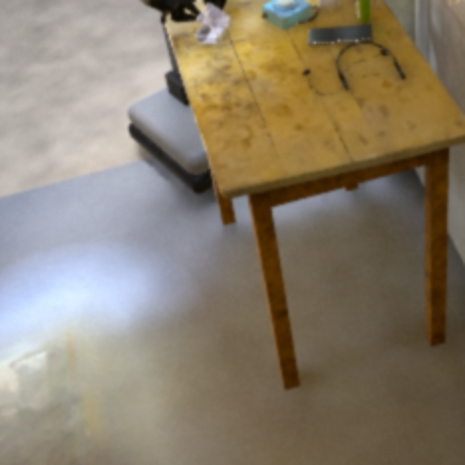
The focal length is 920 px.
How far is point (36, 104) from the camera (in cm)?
376.8
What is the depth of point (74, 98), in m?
3.77
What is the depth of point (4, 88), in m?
3.89
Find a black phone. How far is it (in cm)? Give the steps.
Location: (318, 38)
Edges: (308, 38), (373, 32)
Size in pixels = √((373 - 308)² + (38 - 32)²) = 65 px
Physical size ≈ 16.8 cm
Distance = focal length × physical size / size in pixels = 920 × 16.8 / 65 = 237.8 cm
